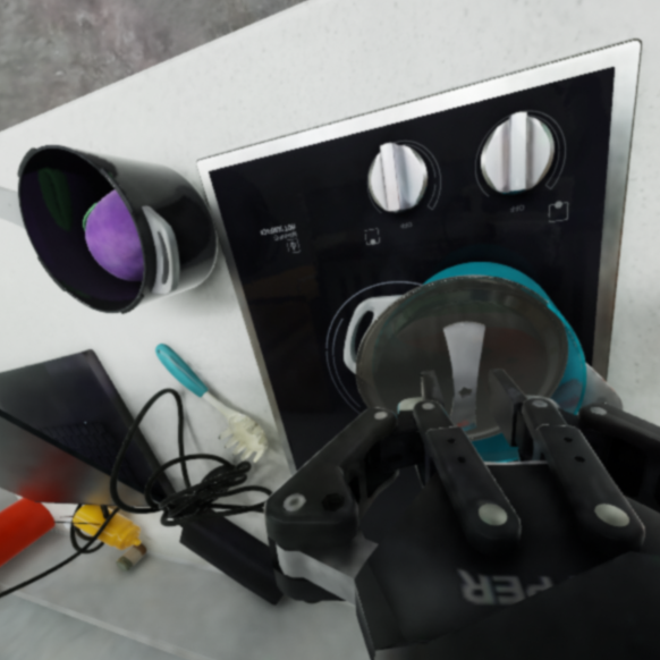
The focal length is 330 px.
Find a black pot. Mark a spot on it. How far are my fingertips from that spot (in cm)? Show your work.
Where the fingertips would meet: pixel (461, 386), depth ≈ 17.3 cm
Black pot: pixel (167, 244), depth ≈ 22.4 cm
Forward = object depth − fingertip depth = 22.4 − 17.3 = 5.1 cm
Right of the fingertips ≈ -18.5 cm
Down from the fingertips ≈ -9.0 cm
Straight-line distance = √(forward² + right² + down²) = √(5.1² + (-18.5)² + (-9.0)²) = 21.2 cm
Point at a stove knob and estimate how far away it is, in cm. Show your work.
Position in the image: (392, 166)
Opposite edges: (398, 145), (398, 211)
Size in the image = 211 − 145 = 66 px
True size ≈ 4.1 cm
Depth = focal length × true size ÷ size in the image = 330 × 4.1 ÷ 66 = 20.5 cm
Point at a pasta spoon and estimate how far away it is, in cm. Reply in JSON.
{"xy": [242, 425], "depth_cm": 37.8}
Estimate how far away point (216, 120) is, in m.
0.257
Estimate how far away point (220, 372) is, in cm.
35.9
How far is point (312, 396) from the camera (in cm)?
32.7
